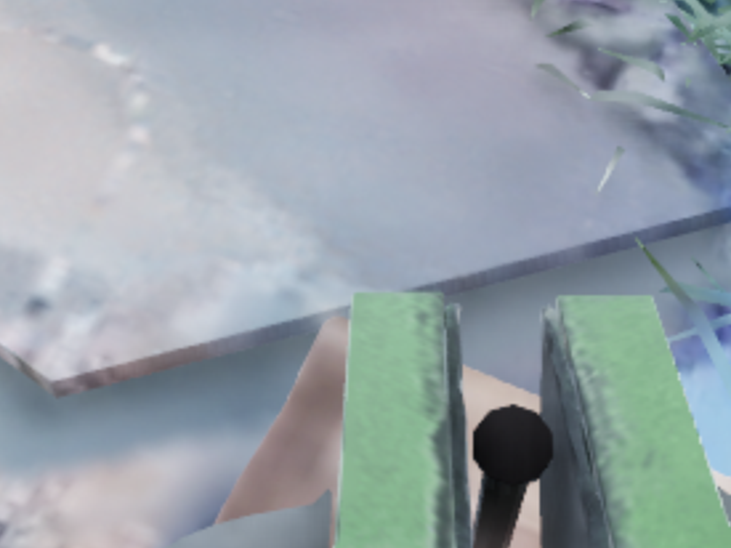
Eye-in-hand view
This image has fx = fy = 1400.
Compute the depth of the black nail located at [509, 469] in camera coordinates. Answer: approximately 0.093m
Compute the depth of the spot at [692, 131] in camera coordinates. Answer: approximately 0.220m
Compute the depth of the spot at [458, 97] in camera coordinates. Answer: approximately 0.222m
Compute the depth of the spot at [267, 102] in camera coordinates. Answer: approximately 0.221m
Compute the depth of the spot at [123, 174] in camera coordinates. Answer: approximately 0.213m
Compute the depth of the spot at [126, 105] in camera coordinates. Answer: approximately 0.220m
